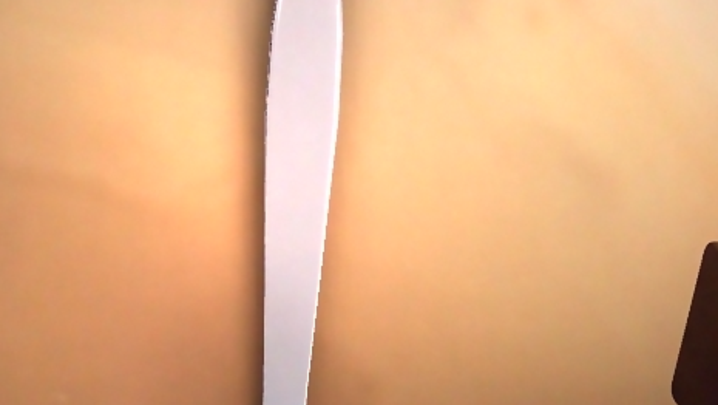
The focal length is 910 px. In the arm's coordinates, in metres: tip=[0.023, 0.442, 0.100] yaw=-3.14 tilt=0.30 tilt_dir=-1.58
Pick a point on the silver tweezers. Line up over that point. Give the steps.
Silver tweezers: at (304, 175)
Spot straight below the gripper: (246, 214)
Offset right in the picture ≈ 0.008 m
Offset up in the picture ≈ 0.006 m
Picture right, in the arm's axes = (cos(yaw), sin(yaw)) = (cos(-3.14), sin(-3.14)) = (-1.000, -0.002)
Picture up, in the arm's axes = (-sin(yaw), cos(yaw)) = (0.002, -1.000)
Move = offset right × picture right + offset up × picture up = 0.008 × (-1.000, -0.002) + 0.006 × (0.002, -1.000) = (-0.008, -0.006) m
Goal = tip + move = (0.023, 0.442) + (-0.008, -0.006) = (0.015, 0.436) m
Length of the move = √((-0.008)² + (-0.006)²) = 0.010 m
Lined up to begin with (within 0.02 m)? 0.010 < 0.02, so yes
